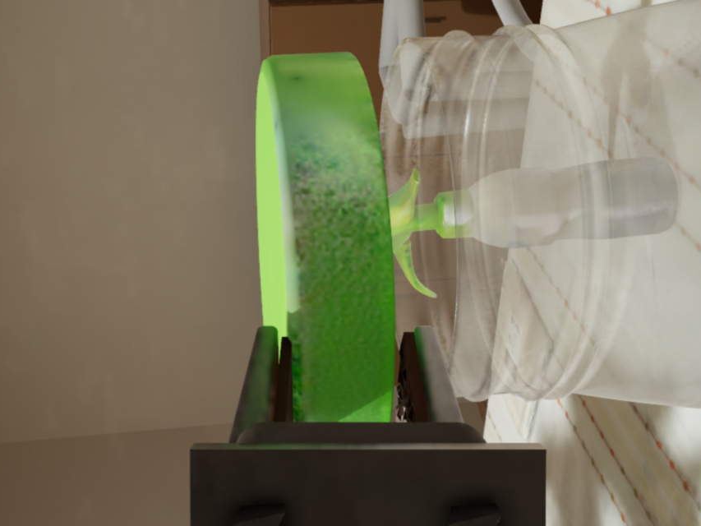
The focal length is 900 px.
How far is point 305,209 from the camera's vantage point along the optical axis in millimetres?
169

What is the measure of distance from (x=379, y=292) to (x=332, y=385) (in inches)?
0.80

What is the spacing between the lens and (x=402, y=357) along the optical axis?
17.1cm

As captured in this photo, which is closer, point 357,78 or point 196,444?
point 196,444

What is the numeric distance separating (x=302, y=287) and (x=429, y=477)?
0.330 ft

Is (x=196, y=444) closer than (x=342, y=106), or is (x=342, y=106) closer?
(x=196, y=444)

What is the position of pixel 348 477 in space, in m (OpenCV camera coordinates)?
(0.000, 0.016, 0.069)

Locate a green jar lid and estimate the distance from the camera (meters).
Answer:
(311, 304), 0.168 meters

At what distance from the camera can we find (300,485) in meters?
0.068

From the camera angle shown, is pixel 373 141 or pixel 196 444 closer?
pixel 196 444

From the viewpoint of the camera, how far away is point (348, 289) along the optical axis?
0.553 ft

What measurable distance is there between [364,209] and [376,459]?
104 millimetres

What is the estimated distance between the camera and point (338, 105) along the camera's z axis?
0.180m

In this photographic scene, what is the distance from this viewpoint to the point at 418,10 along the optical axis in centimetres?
181.8

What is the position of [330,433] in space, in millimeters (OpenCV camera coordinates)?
(-2, 15, 81)

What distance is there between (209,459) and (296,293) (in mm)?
100

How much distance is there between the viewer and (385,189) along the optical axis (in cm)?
17.1

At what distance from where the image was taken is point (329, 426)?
8.4 cm
